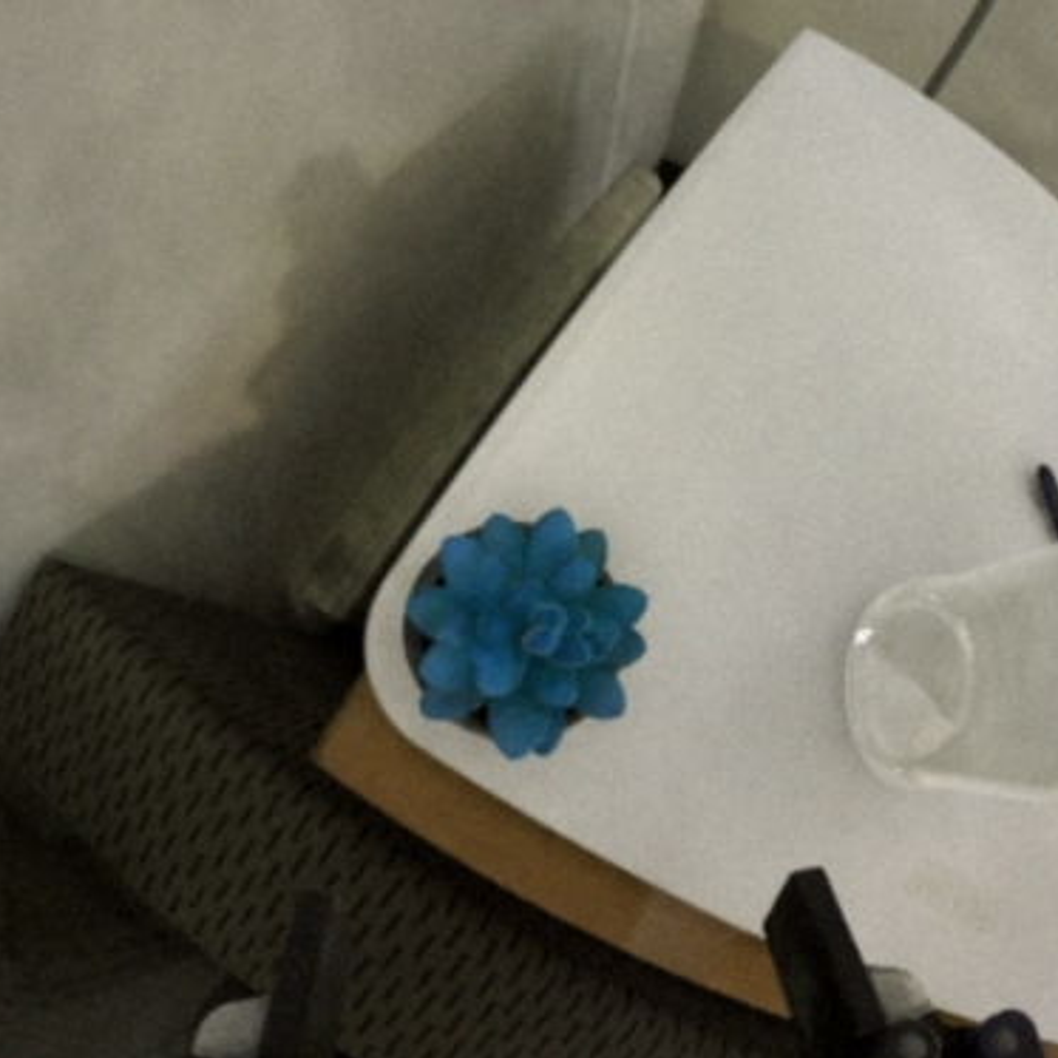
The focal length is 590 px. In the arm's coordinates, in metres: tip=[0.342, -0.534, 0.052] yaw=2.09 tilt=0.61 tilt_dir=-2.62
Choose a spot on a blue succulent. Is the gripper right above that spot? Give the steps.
Blue succulent: pixel (548, 648)
Going straight down, the gripper lands at: (535, 792)
Offset right in the picture ~ -0.002 m
Offset up in the picture ~ 0.048 m
Picture right, in the arm's axes = (cos(yaw), sin(yaw)) = (cos(2.09), sin(2.09)) = (-0.496, 0.868)
Picture up, in the arm's axes = (-sin(yaw), cos(yaw)) = (-0.868, -0.496)
Move = offset right * picture right + offset up * picture up = -0.002 * (-0.496, 0.868) + 0.048 * (-0.868, -0.496) = (-0.041, -0.026) m
New position = tip + move = (0.342, -0.534) + (-0.041, -0.026) = (0.301, -0.560) m
Distance to move = sqrt((-0.041)**2 + (-0.026)**2) = 0.049 m
Lined up (within 0.02 m)? 0.049 >= 0.02, so no
